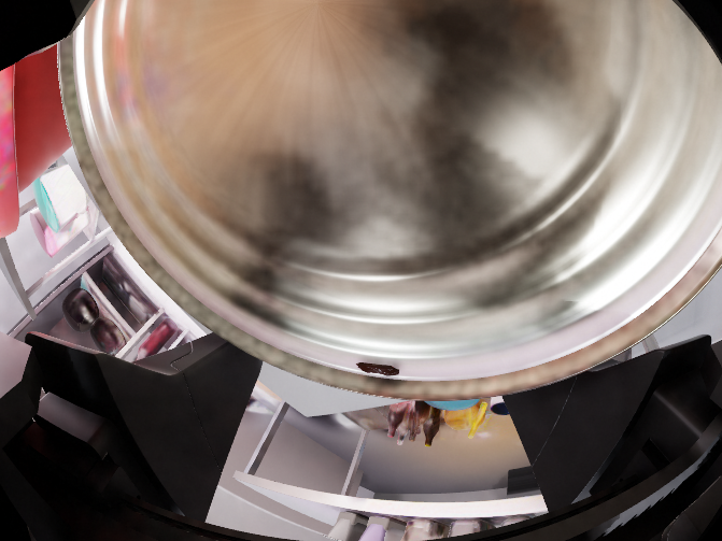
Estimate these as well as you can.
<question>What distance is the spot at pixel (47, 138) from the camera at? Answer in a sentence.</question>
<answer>The scene depth at the spot at pixel (47, 138) is 8.1 cm.</answer>
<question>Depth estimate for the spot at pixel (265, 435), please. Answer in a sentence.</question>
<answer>Seen from the camera, the spot at pixel (265, 435) lies at a depth of 125.4 cm.</answer>
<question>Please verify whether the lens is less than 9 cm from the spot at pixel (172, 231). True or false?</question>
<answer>True.</answer>
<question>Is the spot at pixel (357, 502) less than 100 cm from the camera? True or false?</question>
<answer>True.</answer>
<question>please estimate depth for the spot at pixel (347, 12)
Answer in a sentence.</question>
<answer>The spot at pixel (347, 12) appears at a camera distance of 2.9 cm.</answer>
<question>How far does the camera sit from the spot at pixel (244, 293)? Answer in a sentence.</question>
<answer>In this image, the depth of the spot at pixel (244, 293) is roughly 6.7 cm.</answer>
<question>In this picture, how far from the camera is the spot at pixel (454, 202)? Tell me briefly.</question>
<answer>The depth of the spot at pixel (454, 202) is 4.2 cm.</answer>
